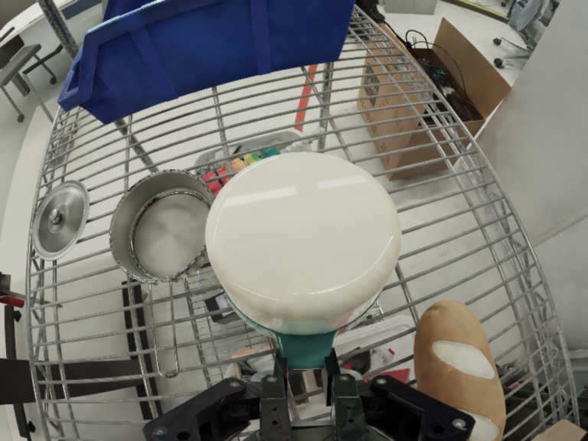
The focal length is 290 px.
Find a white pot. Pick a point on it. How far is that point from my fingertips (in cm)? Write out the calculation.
Where the fingertips would meet: at (305, 361), depth: about 17.3 cm
White pot: at (314, 224), depth: about 16.1 cm
Ahead = object depth - fingertip depth = 16.1 - 17.3 = -1.2 cm
Right of the fingertips: about 0.4 cm
Down from the fingertips: about -9.1 cm
Total distance = sqrt(ahead^2 + right^2 + down^2) = sqrt((-1.2)^2 + 0.4^2 + (-9.1)^2) = 9.2 cm
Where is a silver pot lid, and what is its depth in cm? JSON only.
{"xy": [63, 222], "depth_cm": 24.0}
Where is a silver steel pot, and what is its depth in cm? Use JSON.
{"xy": [145, 215], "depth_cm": 24.4}
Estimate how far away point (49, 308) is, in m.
0.874
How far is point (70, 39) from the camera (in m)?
0.321
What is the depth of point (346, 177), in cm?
18.3
